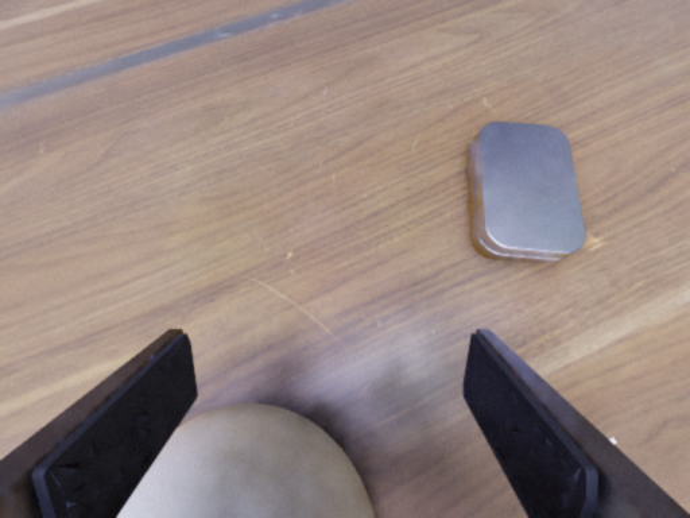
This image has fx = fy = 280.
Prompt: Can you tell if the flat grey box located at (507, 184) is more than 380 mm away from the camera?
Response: no

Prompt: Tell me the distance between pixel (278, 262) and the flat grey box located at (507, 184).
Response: 156 mm

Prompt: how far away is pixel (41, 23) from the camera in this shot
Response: 263 mm

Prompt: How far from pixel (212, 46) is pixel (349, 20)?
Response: 127 mm

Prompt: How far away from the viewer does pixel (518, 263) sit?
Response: 187 mm

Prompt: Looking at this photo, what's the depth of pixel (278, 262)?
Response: 188 mm

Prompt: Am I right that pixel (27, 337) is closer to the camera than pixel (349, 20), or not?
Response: yes

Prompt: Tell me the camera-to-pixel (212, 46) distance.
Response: 252 mm

